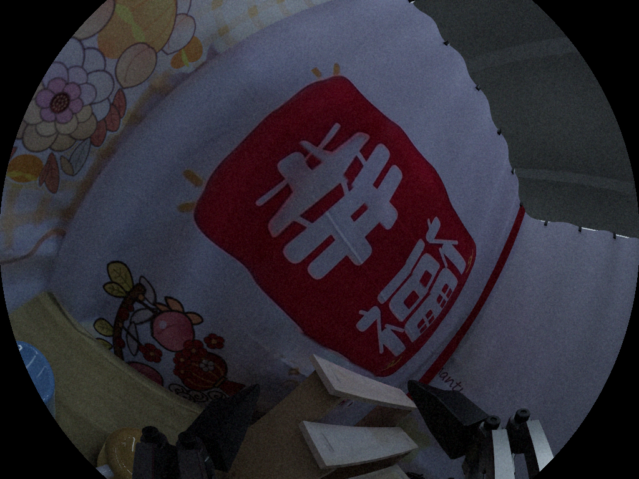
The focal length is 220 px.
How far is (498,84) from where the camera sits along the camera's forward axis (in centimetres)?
84.5

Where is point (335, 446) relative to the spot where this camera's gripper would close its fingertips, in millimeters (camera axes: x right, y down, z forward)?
(10, 157, 68)

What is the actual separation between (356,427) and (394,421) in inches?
5.94

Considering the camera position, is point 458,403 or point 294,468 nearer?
point 458,403

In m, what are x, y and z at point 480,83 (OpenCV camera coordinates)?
(1.103, -1.069, 0.950)

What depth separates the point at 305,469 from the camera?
0.156 metres

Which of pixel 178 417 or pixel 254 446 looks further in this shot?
pixel 178 417

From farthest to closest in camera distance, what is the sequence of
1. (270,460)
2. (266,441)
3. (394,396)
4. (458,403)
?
(394,396), (266,441), (270,460), (458,403)

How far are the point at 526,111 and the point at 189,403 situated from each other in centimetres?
207.7

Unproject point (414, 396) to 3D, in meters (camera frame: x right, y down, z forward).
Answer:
(0.052, 0.086, 0.092)

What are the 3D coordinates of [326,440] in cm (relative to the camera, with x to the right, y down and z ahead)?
(0.8, 23.4, 18.1)

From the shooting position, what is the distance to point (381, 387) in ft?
1.060

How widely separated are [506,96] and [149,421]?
2082mm

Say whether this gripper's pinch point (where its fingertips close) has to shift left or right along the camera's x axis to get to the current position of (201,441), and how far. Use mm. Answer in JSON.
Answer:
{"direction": "left", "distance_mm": 47}

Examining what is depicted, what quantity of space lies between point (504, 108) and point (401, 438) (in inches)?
72.49

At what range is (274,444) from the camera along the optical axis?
0.205 m

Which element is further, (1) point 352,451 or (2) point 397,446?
(2) point 397,446

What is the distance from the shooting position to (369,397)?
0.244 m

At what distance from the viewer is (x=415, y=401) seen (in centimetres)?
8.9

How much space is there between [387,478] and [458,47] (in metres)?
1.953

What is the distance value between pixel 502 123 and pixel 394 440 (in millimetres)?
1884

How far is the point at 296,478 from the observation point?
150mm

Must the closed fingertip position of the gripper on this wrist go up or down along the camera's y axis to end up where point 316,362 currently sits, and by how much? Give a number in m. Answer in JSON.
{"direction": "down", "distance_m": 0.071}

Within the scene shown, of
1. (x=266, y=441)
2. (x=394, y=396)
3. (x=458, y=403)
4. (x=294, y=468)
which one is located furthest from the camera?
(x=394, y=396)

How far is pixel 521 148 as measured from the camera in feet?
3.474

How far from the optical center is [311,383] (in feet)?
0.831

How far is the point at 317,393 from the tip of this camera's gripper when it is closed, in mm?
170
